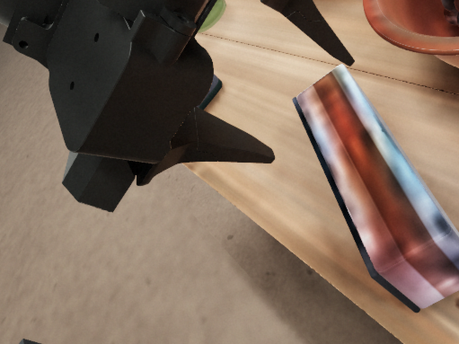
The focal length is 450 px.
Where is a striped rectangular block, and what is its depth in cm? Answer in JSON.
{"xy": [377, 174], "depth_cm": 22.1}
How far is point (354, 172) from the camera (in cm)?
23.0
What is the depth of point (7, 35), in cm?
17.2
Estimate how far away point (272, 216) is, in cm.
32.3
